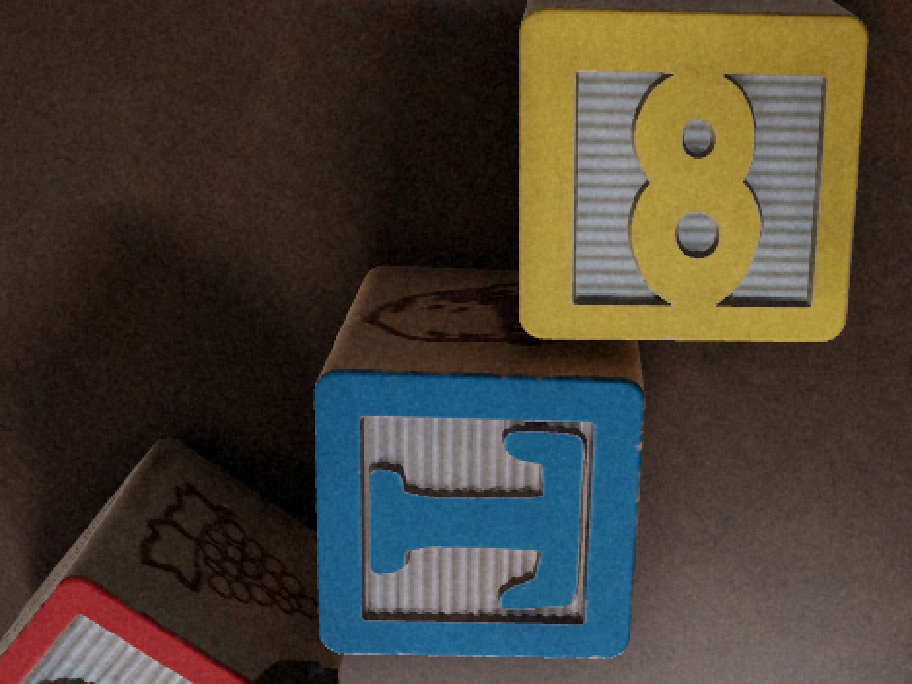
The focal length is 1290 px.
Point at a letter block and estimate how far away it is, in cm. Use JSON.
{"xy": [457, 477], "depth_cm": 12.2}
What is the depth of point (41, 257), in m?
0.144
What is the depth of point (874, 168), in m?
0.146
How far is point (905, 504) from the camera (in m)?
0.158
